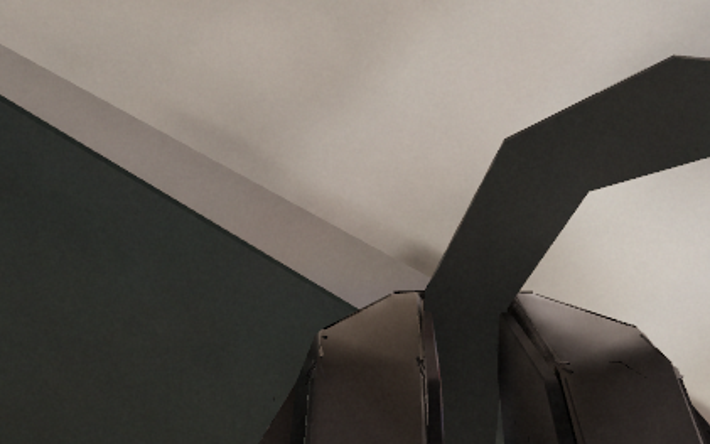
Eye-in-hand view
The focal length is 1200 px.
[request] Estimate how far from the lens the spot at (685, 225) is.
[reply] Approximately 0.133m.
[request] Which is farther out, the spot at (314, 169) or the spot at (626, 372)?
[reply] The spot at (314, 169).
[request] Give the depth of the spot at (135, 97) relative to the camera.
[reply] Approximately 0.115m.
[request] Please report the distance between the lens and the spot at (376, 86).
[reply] Approximately 0.116m.
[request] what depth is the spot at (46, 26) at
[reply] Approximately 0.109m.
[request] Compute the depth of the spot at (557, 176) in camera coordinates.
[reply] Approximately 0.098m.
